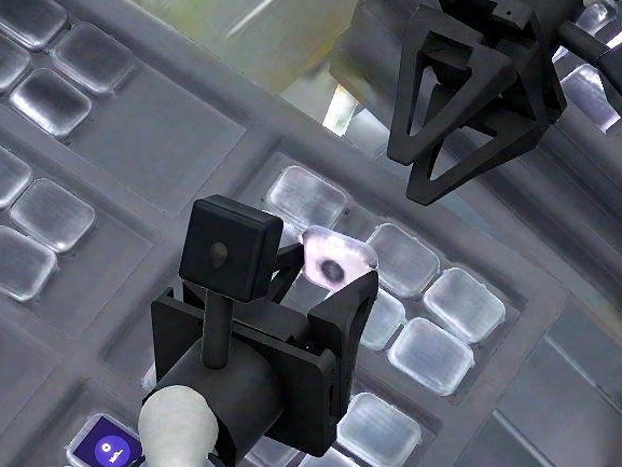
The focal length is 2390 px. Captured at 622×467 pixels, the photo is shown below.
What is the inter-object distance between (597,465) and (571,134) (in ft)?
1.581

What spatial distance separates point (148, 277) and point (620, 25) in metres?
0.429

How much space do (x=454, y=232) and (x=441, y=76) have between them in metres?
0.131

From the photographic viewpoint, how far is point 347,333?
47.48 inches

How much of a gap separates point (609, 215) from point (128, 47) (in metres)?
0.355

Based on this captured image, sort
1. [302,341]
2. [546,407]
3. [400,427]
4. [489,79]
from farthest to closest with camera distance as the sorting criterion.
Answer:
[546,407] → [400,427] → [489,79] → [302,341]

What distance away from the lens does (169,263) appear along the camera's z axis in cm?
141.1

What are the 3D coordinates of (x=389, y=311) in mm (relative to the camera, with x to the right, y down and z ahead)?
(47, 46, 1429)

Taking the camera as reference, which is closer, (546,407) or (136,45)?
(136,45)

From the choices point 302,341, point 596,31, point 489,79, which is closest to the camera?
point 302,341

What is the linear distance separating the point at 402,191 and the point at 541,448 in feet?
1.888

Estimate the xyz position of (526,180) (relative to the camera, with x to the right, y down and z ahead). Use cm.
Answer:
(14.8, -3.6, 164.3)

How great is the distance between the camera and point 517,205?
1.646 m

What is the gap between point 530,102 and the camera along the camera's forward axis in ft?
4.329

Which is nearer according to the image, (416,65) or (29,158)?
(416,65)

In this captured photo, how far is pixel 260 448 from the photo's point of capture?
1375 mm

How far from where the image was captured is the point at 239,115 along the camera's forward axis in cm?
147.6

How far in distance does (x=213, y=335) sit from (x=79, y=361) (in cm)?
22.5

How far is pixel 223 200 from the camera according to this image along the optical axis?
1.157m

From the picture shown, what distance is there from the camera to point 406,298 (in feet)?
4.723

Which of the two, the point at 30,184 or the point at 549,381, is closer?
the point at 30,184

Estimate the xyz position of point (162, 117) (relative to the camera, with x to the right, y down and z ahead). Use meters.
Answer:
(-0.092, -0.072, 1.478)

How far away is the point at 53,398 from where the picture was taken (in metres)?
1.360
